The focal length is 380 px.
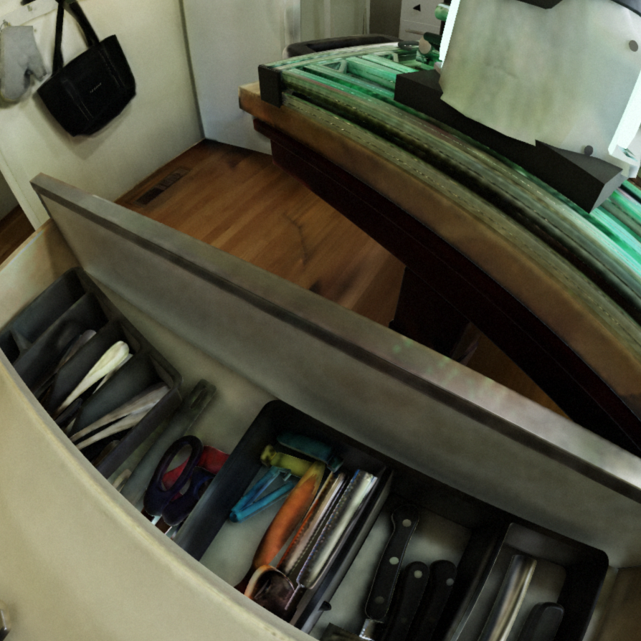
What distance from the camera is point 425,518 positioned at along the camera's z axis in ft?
0.903

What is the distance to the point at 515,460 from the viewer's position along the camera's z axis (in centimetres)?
20.0

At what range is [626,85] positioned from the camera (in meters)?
0.138

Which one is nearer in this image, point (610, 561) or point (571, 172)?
point (571, 172)

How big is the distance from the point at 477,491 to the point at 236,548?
0.204 meters

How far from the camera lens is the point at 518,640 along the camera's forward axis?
0.195 meters

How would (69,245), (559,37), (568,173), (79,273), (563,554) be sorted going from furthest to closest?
(69,245)
(79,273)
(563,554)
(568,173)
(559,37)

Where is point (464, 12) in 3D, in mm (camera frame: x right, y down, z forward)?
(92, -207, 180)

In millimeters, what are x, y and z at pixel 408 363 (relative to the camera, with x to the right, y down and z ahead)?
(47, 23, 199)

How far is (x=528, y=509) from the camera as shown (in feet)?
0.792

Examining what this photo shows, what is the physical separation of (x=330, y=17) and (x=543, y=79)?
1.708 metres

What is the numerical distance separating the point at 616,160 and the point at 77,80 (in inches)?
73.19

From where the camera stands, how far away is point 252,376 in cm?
36.0

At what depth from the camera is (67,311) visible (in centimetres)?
37.4

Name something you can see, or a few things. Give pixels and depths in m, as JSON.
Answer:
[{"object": "scissors", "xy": [155, 496], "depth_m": 0.287}, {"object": "black utensil", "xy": [545, 619], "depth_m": 0.194}, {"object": "teal bag clip", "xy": [300, 444], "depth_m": 0.300}]

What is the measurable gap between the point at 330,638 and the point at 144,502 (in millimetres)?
194

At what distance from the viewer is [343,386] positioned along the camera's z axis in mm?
257
